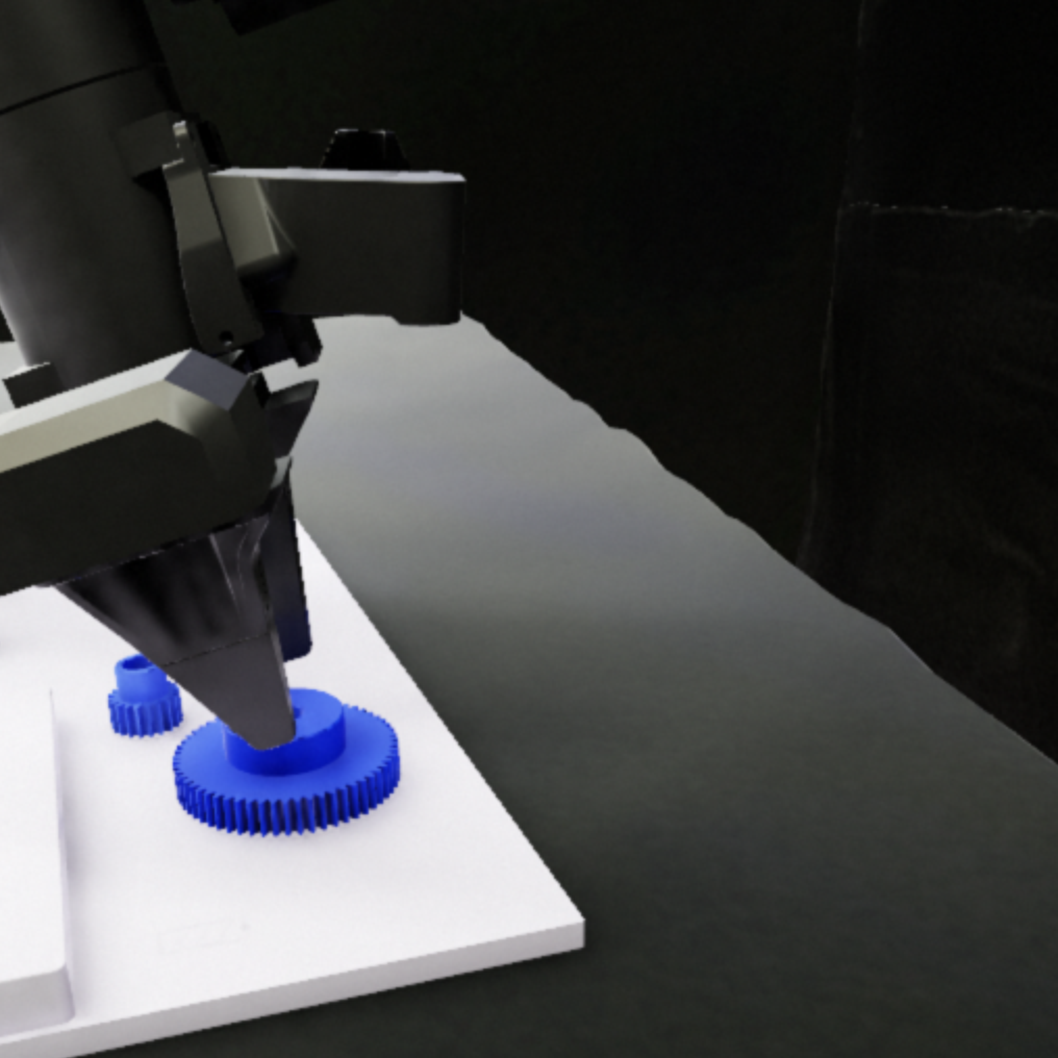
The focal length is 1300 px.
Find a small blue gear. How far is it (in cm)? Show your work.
Location: (148, 698)
Edge pixels: (108, 700), (178, 690)
Apparent size = √((178 - 108)² + (700 - 690)²) = 71 px
Actual size ≈ 2.1 cm
Distance from the camera = focal length · actual size / apparent size = 1300 · 2.1 / 71 = 38.5 cm
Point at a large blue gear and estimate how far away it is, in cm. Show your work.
Location: (334, 782)
Edge pixels: (175, 781), (399, 743)
Apparent size = √((399 - 175)² + (781 - 743)²) = 227 px
Actual size ≈ 6.1 cm
Distance from the camera = focal length · actual size / apparent size = 1300 · 6.1 / 227 = 34.9 cm
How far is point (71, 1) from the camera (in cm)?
27.0
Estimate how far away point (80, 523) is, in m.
0.236
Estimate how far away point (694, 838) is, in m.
0.334
